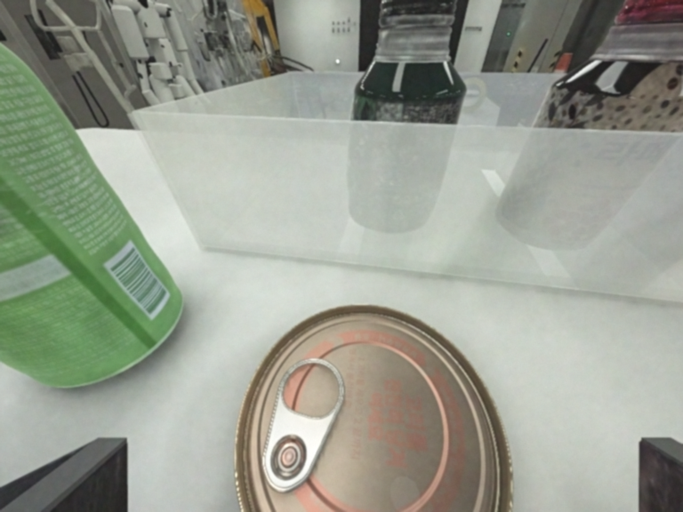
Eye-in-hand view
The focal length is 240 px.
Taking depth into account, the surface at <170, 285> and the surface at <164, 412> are 5.6 cm apart.
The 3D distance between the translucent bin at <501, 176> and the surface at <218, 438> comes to 15.8 cm.
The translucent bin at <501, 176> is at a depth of 10.8 cm.
